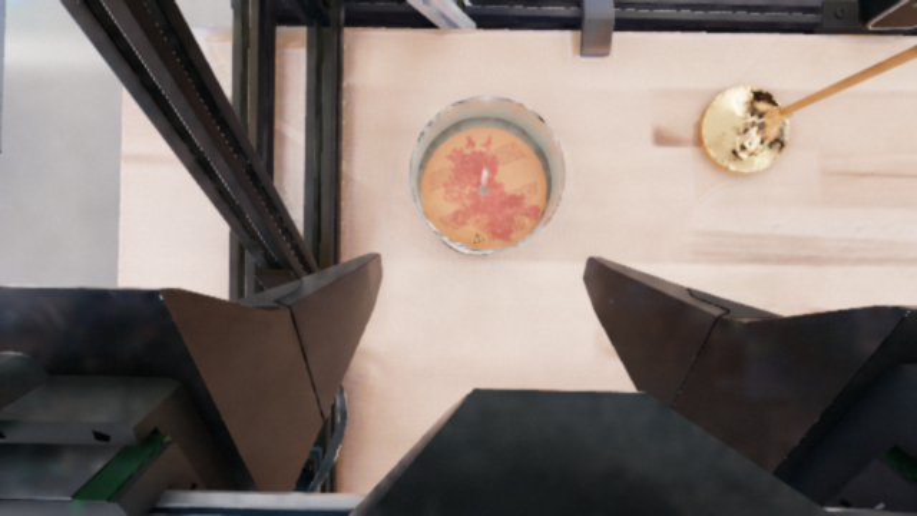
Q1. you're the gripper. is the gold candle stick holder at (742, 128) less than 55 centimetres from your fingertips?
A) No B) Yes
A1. B) Yes

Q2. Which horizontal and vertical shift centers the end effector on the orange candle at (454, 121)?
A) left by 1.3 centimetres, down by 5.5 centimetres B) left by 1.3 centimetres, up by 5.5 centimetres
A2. B) left by 1.3 centimetres, up by 5.5 centimetres

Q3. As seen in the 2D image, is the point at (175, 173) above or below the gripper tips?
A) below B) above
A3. B) above

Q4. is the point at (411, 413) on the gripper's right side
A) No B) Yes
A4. A) No

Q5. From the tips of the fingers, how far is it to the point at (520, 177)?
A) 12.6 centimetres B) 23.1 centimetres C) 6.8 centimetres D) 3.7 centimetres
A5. C) 6.8 centimetres

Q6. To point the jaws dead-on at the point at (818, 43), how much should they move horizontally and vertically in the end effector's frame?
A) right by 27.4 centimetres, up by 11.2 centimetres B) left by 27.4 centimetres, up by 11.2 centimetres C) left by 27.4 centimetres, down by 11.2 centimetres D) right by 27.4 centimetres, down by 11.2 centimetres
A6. A) right by 27.4 centimetres, up by 11.2 centimetres

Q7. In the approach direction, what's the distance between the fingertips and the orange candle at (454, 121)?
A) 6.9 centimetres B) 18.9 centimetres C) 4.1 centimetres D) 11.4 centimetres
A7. A) 6.9 centimetres

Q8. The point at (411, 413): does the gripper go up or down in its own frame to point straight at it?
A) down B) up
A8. A) down

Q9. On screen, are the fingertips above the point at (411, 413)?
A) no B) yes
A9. B) yes

